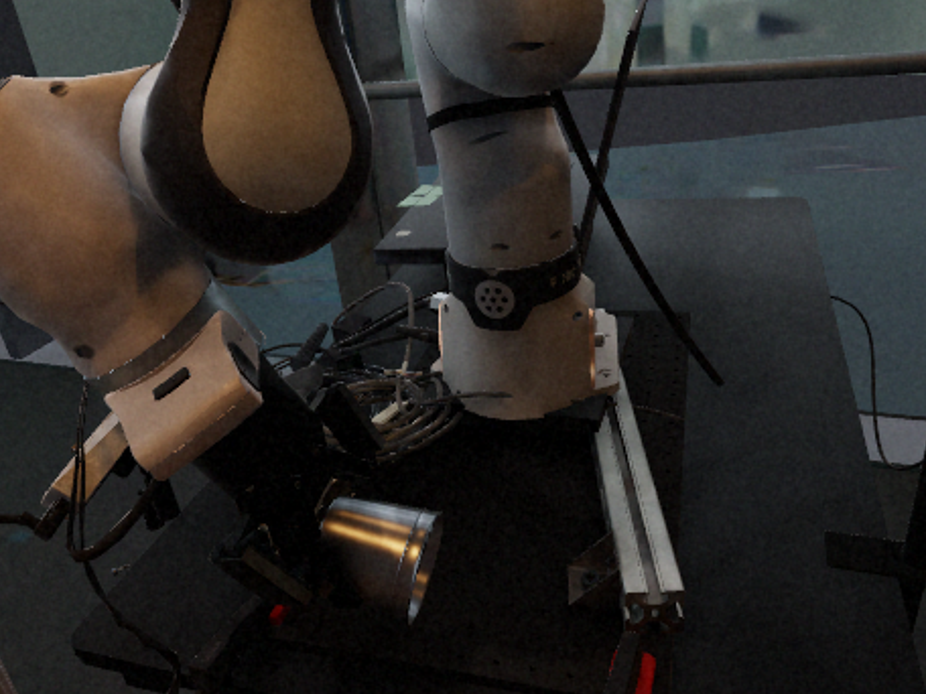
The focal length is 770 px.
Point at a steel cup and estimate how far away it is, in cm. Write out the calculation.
Pixel: (399, 567)
Endpoints: (363, 601), (388, 503)
Span in the image = sqrt((388 - 363)^2 + (601 - 503)^2) = 101 px
Real span: about 6.4 cm
Depth = focal length * real span / span in the image = 770 * 6.4 / 101 = 48.8 cm
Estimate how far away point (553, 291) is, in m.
0.653
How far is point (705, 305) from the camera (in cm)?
97.5
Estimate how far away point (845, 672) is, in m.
0.500
